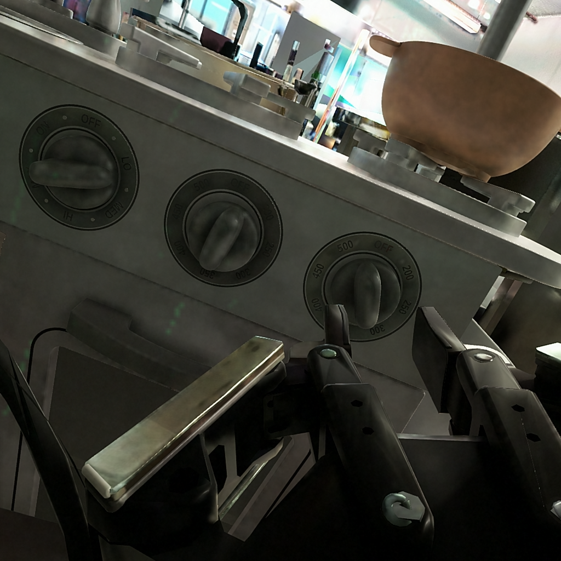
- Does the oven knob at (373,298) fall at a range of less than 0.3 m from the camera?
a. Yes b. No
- a
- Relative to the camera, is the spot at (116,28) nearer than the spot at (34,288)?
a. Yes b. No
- b
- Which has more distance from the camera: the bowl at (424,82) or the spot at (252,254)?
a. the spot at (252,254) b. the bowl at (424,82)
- b
